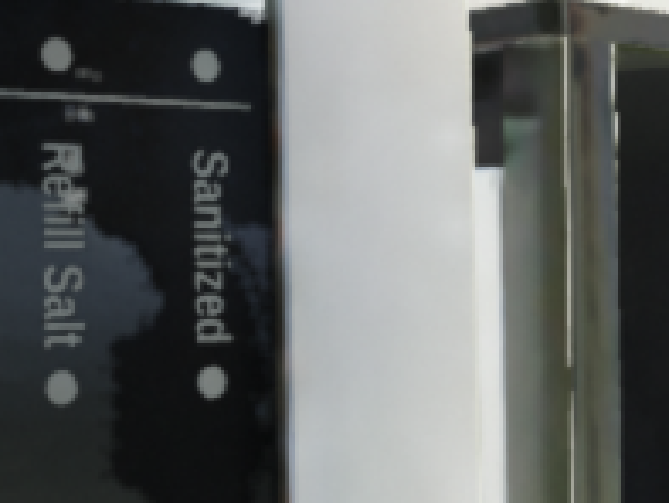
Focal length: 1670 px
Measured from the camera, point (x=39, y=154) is 13.9cm away.
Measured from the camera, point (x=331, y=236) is 15.5cm away.
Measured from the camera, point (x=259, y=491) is 15.1cm away.
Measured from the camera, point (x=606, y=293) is 105.1cm away.
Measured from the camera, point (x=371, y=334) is 15.8cm away.
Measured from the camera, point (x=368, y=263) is 15.8cm away.
